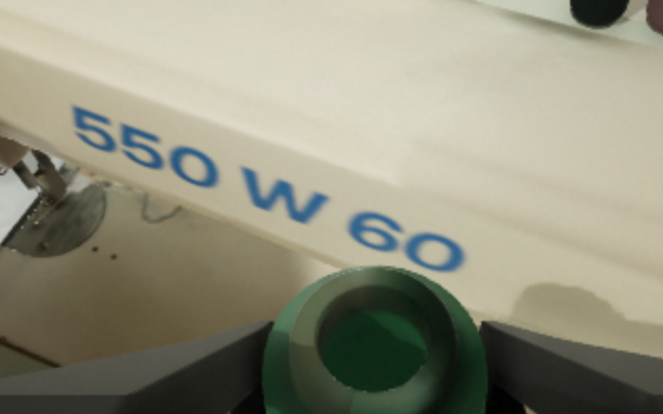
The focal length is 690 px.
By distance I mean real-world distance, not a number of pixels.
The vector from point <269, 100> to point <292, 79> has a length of 1.0 cm.
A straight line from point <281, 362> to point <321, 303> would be 1.4 cm long.
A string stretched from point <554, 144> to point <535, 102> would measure 1.6 cm.
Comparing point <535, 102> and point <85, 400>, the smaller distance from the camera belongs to point <85, 400>.
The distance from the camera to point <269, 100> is 21.3 cm.
